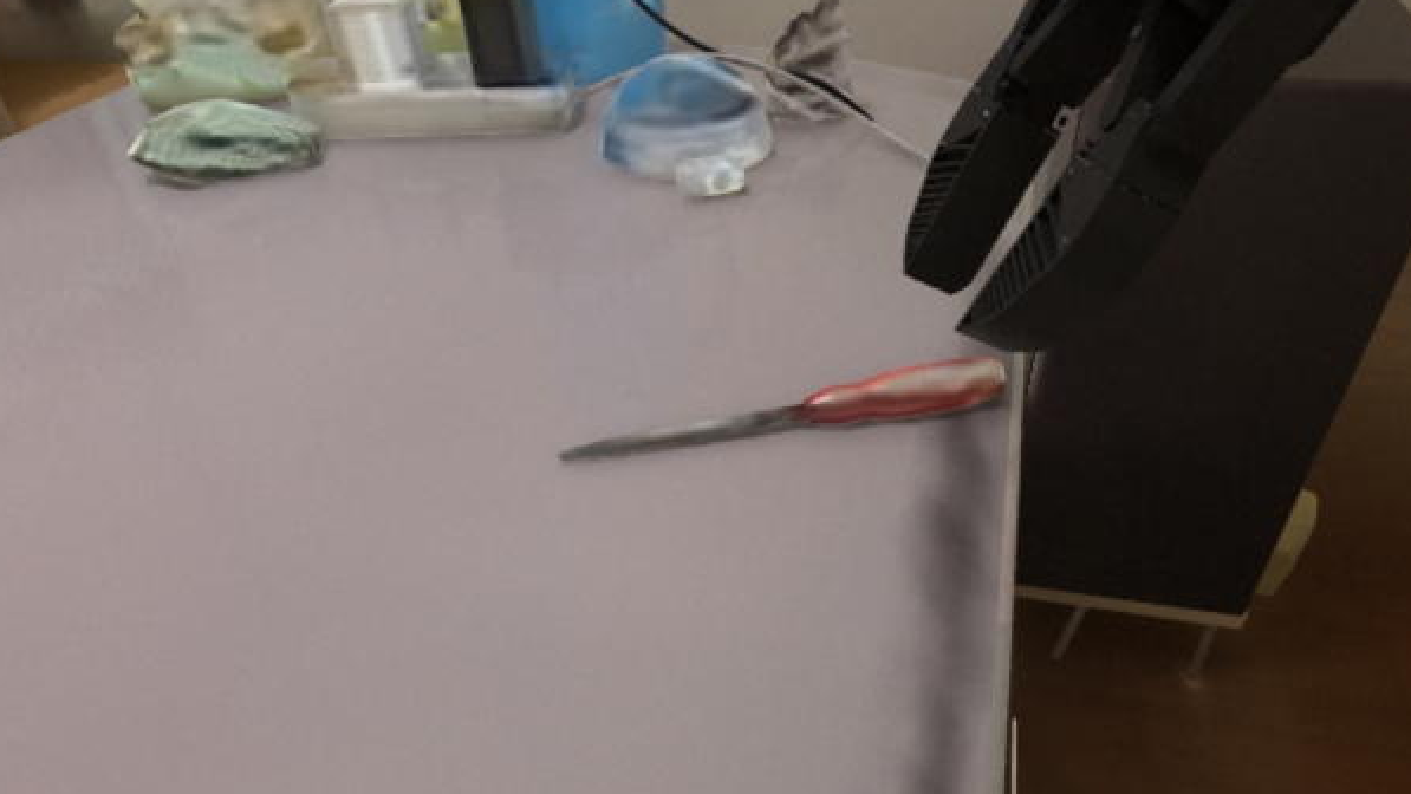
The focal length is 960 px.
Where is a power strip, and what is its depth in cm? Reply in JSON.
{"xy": [436, 95], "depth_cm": 62.9}
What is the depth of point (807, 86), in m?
0.59
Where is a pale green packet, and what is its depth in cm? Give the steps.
Pixel: (223, 154)
Edges: (223, 99), (223, 179)
Apparent size = 179 − 99 = 80 px
Physical size ≈ 5.1 cm
Depth = focal length × physical size ÷ apparent size = 960 × 5.1 ÷ 80 = 61.2 cm
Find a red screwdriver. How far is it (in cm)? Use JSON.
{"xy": [932, 386], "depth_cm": 37.0}
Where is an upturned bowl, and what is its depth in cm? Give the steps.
Pixel: (646, 140)
Edges: (605, 116), (767, 116)
Apparent size = 767 − 605 = 162 px
Physical size ≈ 9.9 cm
Depth = focal length × physical size ÷ apparent size = 960 × 9.9 ÷ 162 = 58.7 cm
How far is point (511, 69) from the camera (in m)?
0.61
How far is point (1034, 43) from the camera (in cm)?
30.4
